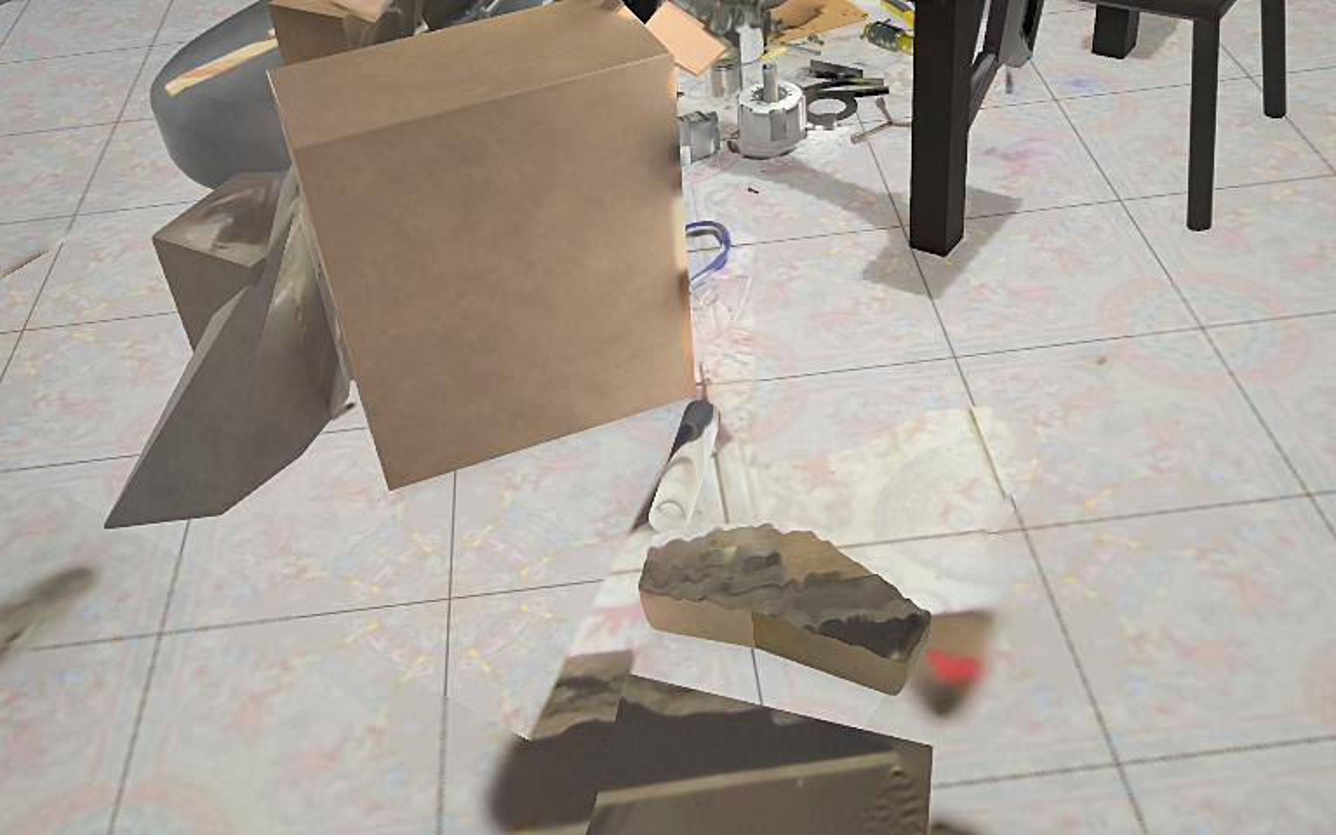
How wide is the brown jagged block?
I'd estimate 0.13 m.
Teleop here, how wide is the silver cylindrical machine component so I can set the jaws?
It measures about 0.10 m.
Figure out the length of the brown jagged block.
0.28 m, roughly.
